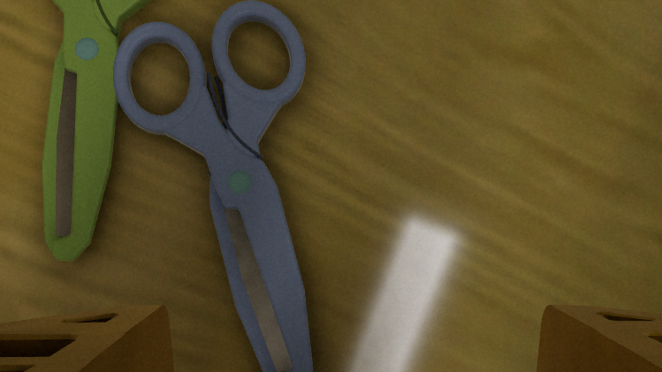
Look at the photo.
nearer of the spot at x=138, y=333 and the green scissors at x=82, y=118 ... The spot at x=138, y=333
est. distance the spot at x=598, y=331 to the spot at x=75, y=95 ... 212 millimeters
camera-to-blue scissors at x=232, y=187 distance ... 247 millimeters
